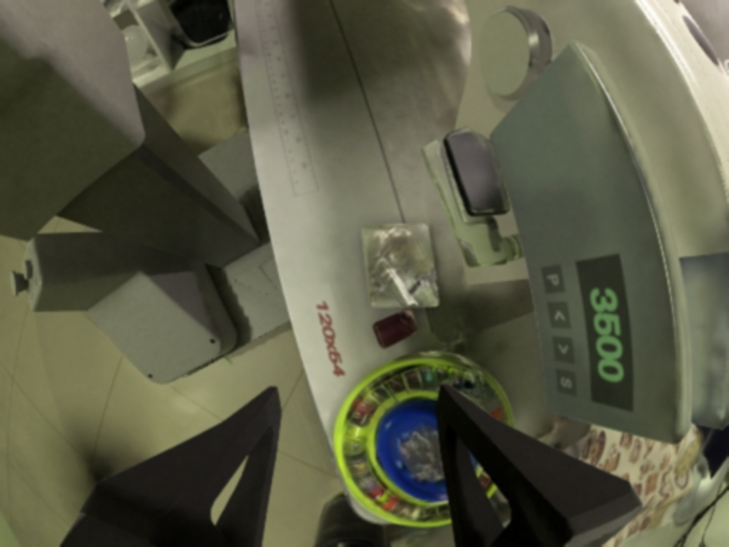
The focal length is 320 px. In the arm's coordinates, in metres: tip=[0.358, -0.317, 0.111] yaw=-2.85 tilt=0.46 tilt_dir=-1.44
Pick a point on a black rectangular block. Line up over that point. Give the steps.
Black rectangular block: at (469, 207)
Spot straight below the gripper: (343, 346)
Error right in the picture ≈ 0.052 m
Error up in the picture ≈ 0.079 m
Picture right, in the arm's axes = (cos(yaw), sin(yaw)) = (cos(-2.85), sin(-2.85)) = (-0.958, -0.287)
Picture up, in the arm's axes = (-sin(yaw), cos(yaw)) = (0.287, -0.958)
Move = error right * picture right + error up * picture up = 0.052 * (-0.958, -0.287) + 0.079 * (0.287, -0.958) = (-0.027, -0.091) m
Target = tip + move = (0.358, -0.317) + (-0.027, -0.091) = (0.331, -0.408) m
Length of the move = sqrt((-0.027)^2 + (-0.091)^2) = 0.095 m
Lined up before moving (within 0.02 m)? 0.095 >= 0.02, so no
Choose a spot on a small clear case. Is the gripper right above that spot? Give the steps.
Small clear case: at (407, 258)
Spot straight below the gripper: (343, 346)
Error right in the picture ≈ 0.048 m
Error up in the picture ≈ 0.068 m
Picture right, in the arm's axes = (cos(yaw), sin(yaw)) = (cos(-2.85), sin(-2.85)) = (-0.958, -0.287)
Picture up, in the arm's axes = (-sin(yaw), cos(yaw)) = (0.287, -0.958)
Move = error right * picture right + error up * picture up = 0.048 * (-0.958, -0.287) + 0.068 * (0.287, -0.958) = (-0.026, -0.079) m
Target = tip + move = (0.358, -0.317) + (-0.026, -0.079) = (0.332, -0.396) m
Length of the move = sqrt((-0.026)^2 + (-0.079)^2) = 0.083 m
Lined up (within 0.02 m)? 0.083 >= 0.02, so no
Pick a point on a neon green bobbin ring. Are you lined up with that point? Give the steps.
Neon green bobbin ring: at (355, 462)
Spot straight below the gripper: (343, 346)
Error right in the picture ≈ 0.008 m
Error up in the picture ≈ -0.090 m
Picture right, in the arm's axes = (cos(yaw), sin(yaw)) = (cos(-2.85), sin(-2.85)) = (-0.958, -0.287)
Picture up, in the arm's axes = (-sin(yaw), cos(yaw)) = (0.287, -0.958)
Move = error right * picture right + error up * picture up = 0.008 * (-0.958, -0.287) + (-0.090) * (0.287, -0.958) = (-0.033, 0.084) m
Target = tip + move = (0.358, -0.317) + (-0.033, 0.084) = (0.325, -0.233) m
Length of the move = sqrt((-0.033)^2 + 0.084^2) = 0.090 m
Lined up (within 0.02 m)? 0.090 >= 0.02, so no
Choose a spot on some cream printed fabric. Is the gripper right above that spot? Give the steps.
Cream printed fabric: at (679, 455)
Spot straight below the gripper: (343, 346)
Error right in the picture ≈ 0.360 m
Error up in the picture ≈ -0.143 m
Picture right, in the arm's axes = (cos(yaw), sin(yaw)) = (cos(-2.85), sin(-2.85)) = (-0.958, -0.287)
Picture up, in the arm's axes = (-sin(yaw), cos(yaw)) = (0.287, -0.958)
Move = error right * picture right + error up * picture up = 0.360 * (-0.958, -0.287) + (-0.143) * (0.287, -0.958) = (-0.386, 0.034) m
Target = tip + move = (0.358, -0.317) + (-0.386, 0.034) = (-0.028, -0.283) m
Length of the move = sqrt((-0.386)^2 + 0.034^2) = 0.387 m
Lined up (within 0.02 m)? 0.387 >= 0.02, so no
